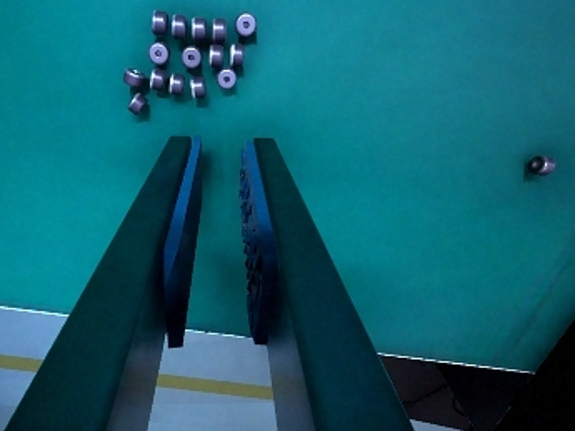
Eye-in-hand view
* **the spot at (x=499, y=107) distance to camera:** 11.0 cm
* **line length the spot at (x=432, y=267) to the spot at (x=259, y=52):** 9.8 cm
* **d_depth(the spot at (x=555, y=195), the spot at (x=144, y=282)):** 9.1 cm
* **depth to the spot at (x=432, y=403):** 94.0 cm
